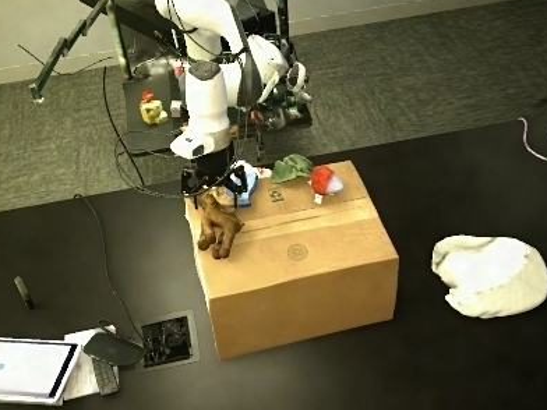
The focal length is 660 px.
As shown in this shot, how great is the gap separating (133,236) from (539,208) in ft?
4.01

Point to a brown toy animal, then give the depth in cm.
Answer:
(219,200), 164.7 cm

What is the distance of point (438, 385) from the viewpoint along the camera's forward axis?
5.274 feet

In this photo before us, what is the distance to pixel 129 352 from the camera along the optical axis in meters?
1.70

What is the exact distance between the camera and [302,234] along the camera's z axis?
5.305ft

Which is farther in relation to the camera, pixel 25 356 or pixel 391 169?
pixel 391 169

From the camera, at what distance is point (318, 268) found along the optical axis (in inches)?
60.66

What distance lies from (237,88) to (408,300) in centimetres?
75.6

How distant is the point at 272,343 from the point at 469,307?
1.661 feet

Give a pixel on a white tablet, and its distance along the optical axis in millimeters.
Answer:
[7, 380], 1593 millimeters

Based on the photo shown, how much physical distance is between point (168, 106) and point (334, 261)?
100.3cm

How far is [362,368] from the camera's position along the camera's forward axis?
1.65 meters

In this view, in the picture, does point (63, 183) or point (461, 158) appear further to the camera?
point (63, 183)

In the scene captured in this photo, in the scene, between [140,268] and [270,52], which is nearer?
[140,268]

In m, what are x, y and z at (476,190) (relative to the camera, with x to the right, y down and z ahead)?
(0.627, -0.046, 2.064)

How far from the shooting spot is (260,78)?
4.780ft

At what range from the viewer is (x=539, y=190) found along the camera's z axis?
2.05 m

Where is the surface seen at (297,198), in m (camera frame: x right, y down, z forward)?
(0.063, -0.016, 1.706)

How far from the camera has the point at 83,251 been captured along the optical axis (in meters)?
1.97
